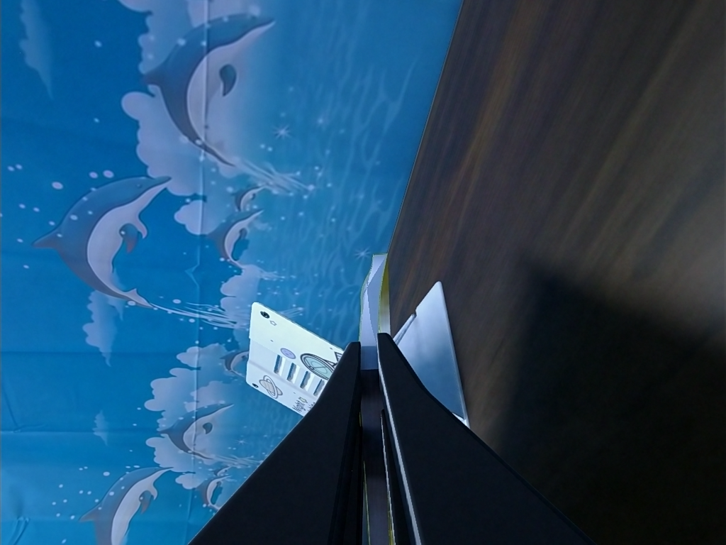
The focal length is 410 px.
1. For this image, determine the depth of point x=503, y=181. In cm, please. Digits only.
30.4
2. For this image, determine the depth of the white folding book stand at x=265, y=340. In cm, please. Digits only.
37.8
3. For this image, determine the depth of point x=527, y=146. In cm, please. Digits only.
27.9
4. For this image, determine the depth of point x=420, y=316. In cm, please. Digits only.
42.7
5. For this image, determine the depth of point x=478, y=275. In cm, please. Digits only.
32.6
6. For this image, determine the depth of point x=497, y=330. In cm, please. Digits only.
29.6
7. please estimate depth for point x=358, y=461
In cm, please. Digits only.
9.7
